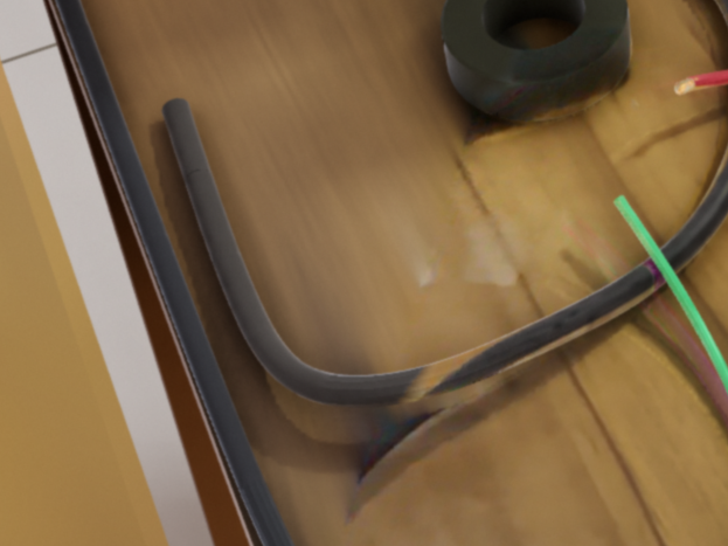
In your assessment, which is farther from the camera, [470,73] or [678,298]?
[470,73]

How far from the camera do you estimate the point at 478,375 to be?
0.877 m

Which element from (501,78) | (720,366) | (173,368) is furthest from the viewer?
(173,368)

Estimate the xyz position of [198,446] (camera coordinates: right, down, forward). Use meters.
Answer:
(-0.082, 0.085, 1.545)

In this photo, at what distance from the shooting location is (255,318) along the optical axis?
91.6 cm

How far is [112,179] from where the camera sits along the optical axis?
1393 millimetres

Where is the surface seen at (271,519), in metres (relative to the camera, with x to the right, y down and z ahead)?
(-0.026, 0.069, 0.872)

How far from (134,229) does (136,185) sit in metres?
0.020

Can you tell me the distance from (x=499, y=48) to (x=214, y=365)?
0.137m

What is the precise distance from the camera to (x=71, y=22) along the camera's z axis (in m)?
1.012

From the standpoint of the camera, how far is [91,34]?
101.0 centimetres

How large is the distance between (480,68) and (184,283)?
113 millimetres

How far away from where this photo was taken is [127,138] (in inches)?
38.43

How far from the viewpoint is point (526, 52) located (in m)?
0.959

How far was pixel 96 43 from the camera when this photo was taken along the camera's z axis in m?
1.008

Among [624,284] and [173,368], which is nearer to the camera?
[624,284]

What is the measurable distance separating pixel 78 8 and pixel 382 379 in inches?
8.07
